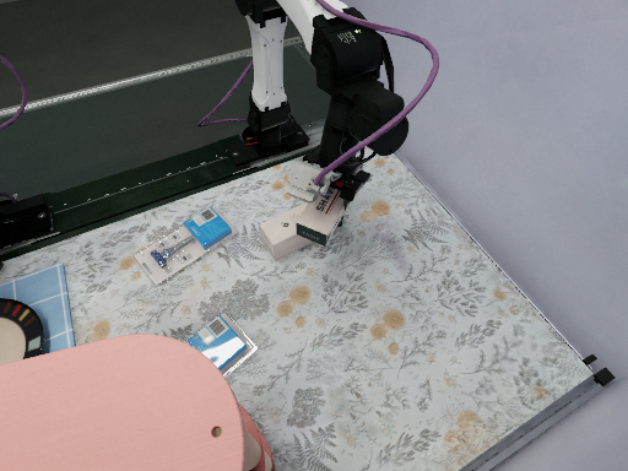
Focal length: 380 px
Query: Of the two, the small box @ (x=285, y=252) and the spot at (x=256, y=146), which one is farther back?
Result: spot at (x=256, y=146)
Query: Of the two, the spot at (x=68, y=356) and the packaged shaving razor @ (x=177, y=253), which one is farther back?
Result: packaged shaving razor @ (x=177, y=253)
Query: Of the two, the spot at (x=233, y=54) and the spot at (x=605, y=353), which one is farther back?
Result: spot at (x=233, y=54)
Query: Of the two, the spot at (x=355, y=277) and the spot at (x=541, y=126), which one is farther back?
Result: spot at (x=355, y=277)
